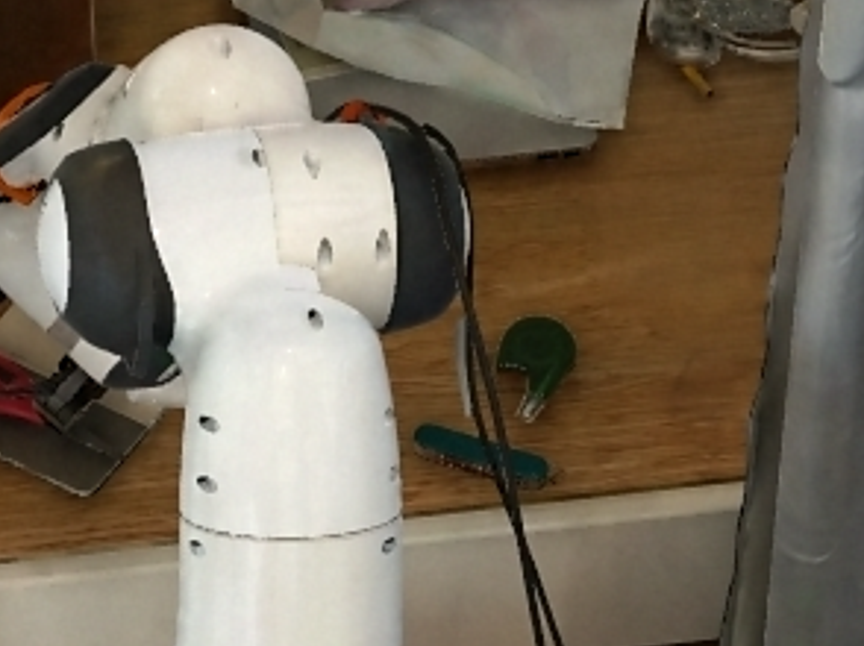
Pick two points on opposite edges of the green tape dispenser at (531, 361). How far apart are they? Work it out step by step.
Physical span ≈ 5.3 cm
Edges: (501, 337), (561, 386)
Apparent span = √((561 - 501)² + (386 - 337)²) = 77 px
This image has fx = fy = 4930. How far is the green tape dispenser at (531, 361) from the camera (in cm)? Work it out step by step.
Distance = focal length × physical span / apparent span = 4930 × 5.3 / 77 = 339.3 cm
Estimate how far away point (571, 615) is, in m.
3.205
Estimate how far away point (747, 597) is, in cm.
299.4
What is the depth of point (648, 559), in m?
3.174
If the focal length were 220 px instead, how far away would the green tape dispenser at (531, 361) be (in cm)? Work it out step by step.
Distance = focal length × physical span / apparent span = 220 × 5.3 / 77 = 15.1 cm
